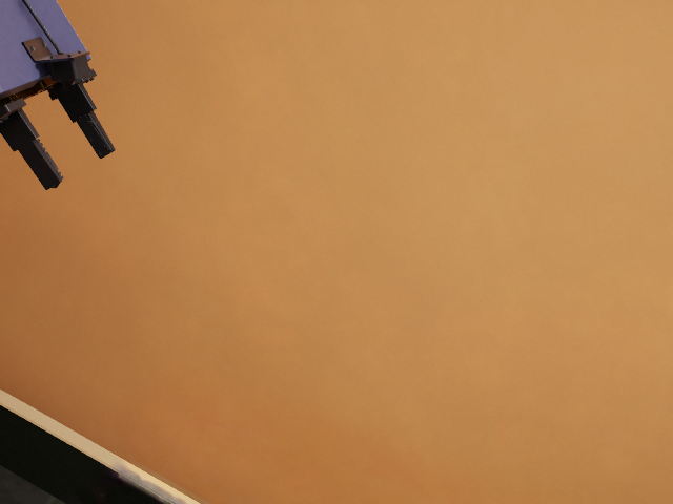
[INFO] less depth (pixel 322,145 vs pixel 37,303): Pixel 322,145.
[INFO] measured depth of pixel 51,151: 1.41 meters.
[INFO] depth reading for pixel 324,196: 1.27 meters.
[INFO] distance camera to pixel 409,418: 1.33 meters.
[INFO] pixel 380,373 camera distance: 1.32 meters.
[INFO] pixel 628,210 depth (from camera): 1.14 meters.
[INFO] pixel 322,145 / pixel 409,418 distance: 0.37 meters.
